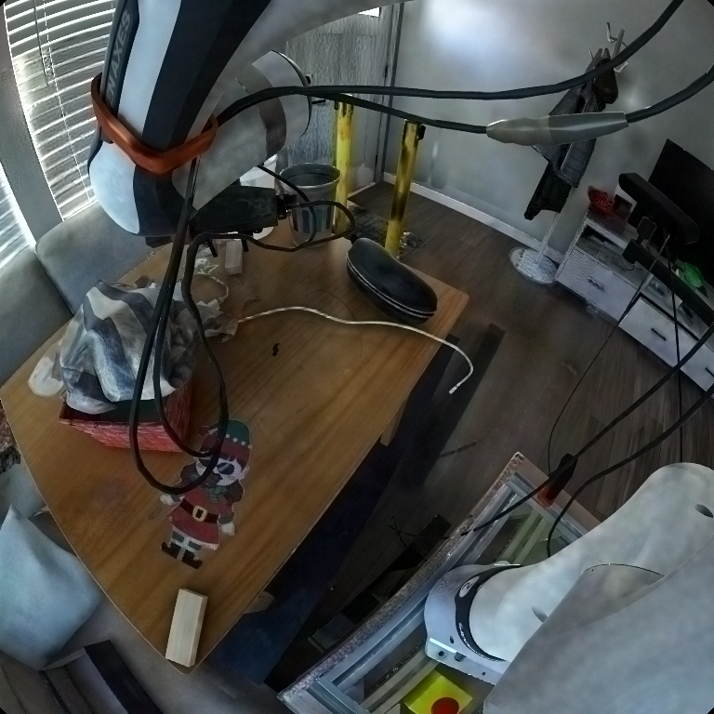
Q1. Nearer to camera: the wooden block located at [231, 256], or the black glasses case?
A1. The black glasses case is nearer.

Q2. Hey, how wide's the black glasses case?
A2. My estimate is 6.7 cm.

